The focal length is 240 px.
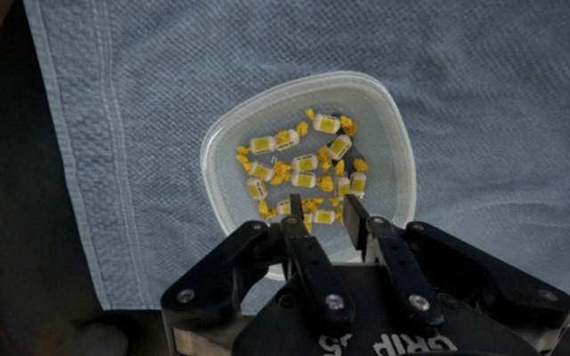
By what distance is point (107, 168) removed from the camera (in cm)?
24.5

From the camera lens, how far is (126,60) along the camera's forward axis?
21.0 cm

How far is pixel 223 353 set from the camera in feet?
0.232

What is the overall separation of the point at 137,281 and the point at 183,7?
30.9cm

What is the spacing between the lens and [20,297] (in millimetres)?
307

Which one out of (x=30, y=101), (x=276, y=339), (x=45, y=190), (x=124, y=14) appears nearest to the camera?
(x=276, y=339)

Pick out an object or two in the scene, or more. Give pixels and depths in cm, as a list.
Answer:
- wrapped candy [301,177]: 24.1 cm

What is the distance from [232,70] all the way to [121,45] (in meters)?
0.099

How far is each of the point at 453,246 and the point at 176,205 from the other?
24.9cm

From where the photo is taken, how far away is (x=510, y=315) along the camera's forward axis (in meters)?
0.078

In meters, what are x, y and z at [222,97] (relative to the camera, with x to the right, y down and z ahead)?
(-0.061, -0.078, 0.230)

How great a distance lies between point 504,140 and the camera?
0.247 m

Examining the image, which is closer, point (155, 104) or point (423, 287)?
point (423, 287)

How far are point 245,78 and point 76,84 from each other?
0.158 m

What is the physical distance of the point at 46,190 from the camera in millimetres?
260

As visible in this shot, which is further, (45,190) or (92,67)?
(45,190)

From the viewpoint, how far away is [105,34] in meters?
0.210

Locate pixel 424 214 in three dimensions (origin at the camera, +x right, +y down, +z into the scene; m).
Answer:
(0.161, 0.043, 0.275)
